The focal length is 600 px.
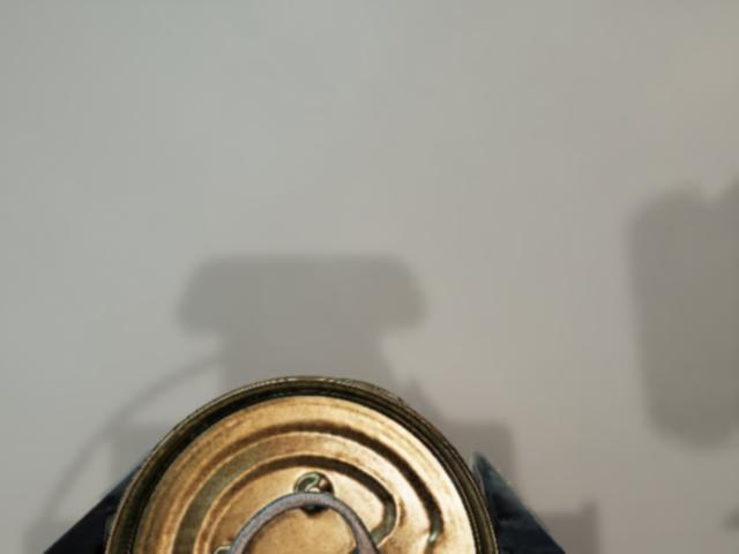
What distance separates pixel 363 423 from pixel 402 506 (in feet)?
0.043

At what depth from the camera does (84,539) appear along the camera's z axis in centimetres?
8.3

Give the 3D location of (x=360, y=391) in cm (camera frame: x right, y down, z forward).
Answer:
(-0.1, 1.6, 8.5)

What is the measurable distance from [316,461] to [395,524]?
14 mm

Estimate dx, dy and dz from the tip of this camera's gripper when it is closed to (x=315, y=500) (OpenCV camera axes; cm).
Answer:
(0.2, -0.5, -2.2)

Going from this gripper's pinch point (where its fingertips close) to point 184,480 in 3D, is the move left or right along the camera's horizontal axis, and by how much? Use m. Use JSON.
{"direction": "left", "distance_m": 0.017}

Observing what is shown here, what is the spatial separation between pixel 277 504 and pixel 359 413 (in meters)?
0.017

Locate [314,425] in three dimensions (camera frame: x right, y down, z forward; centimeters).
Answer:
(-0.8, 2.2, 8.7)

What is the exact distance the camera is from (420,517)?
8.5cm

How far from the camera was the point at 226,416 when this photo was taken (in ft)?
0.286

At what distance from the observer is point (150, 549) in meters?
0.084

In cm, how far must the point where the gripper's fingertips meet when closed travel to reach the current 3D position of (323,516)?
2.1

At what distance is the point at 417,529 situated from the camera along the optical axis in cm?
8.5

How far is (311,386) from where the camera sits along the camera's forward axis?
0.086 meters

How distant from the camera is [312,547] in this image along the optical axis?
8.5 cm

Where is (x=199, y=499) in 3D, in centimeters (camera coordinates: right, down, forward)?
(-2.4, 3.2, 8.5)

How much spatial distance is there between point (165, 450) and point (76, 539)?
0.017 m

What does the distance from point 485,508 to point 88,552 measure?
2.14 inches

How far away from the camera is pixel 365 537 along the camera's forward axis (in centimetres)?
8.3

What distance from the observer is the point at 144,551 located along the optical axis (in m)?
0.084
